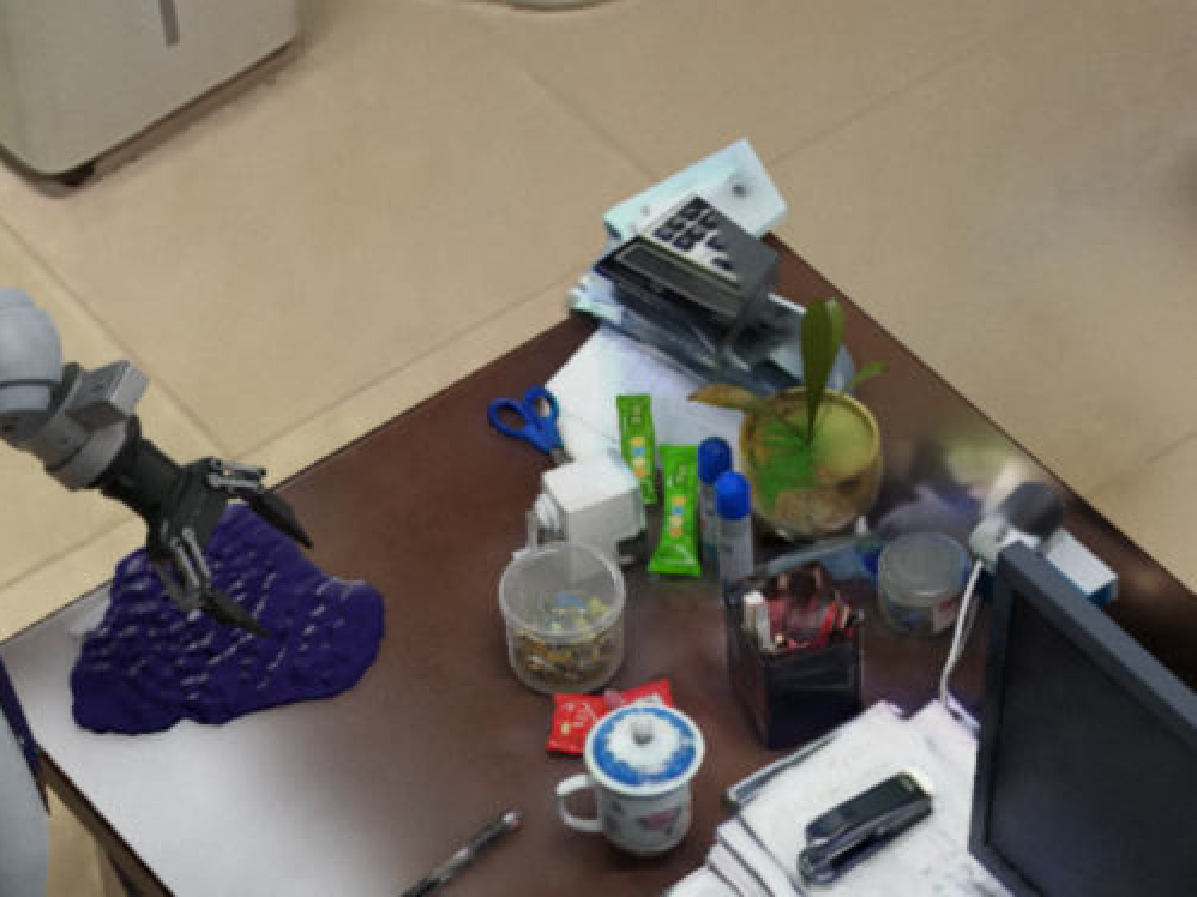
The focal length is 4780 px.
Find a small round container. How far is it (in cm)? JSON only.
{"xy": [907, 581], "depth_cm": 374.0}
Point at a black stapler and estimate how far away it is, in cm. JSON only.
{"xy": [879, 821], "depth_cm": 350.4}
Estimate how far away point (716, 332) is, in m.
3.951
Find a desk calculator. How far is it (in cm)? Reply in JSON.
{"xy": [696, 250], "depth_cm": 400.4}
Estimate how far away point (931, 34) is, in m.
5.431
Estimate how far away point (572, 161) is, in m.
5.322
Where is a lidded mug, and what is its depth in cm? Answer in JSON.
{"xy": [615, 749], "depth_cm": 356.1}
